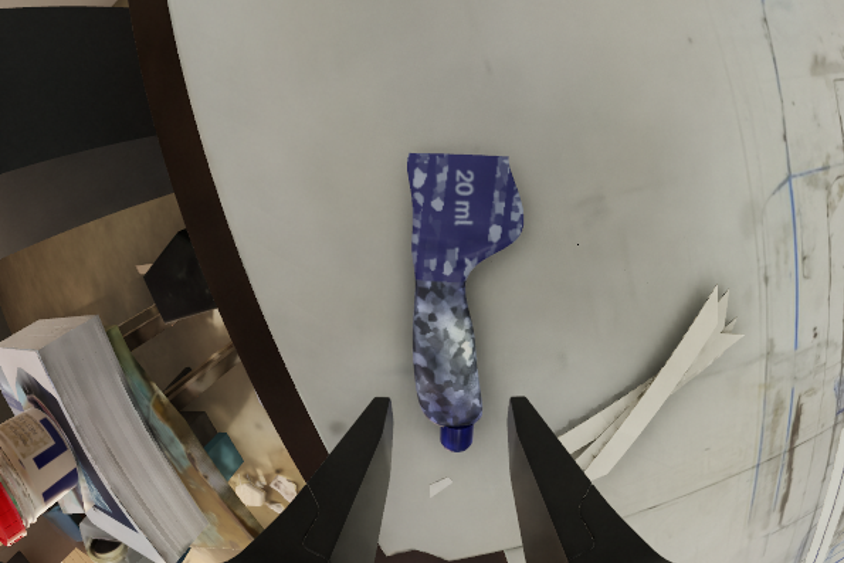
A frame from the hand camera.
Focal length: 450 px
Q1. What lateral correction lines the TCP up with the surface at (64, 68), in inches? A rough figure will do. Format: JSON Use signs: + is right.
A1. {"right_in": -11}

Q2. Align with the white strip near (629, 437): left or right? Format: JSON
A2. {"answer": "right"}

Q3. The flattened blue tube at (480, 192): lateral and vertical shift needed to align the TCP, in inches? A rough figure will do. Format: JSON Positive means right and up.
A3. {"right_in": 0, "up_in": 2}

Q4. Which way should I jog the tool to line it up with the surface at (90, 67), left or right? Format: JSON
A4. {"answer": "left"}

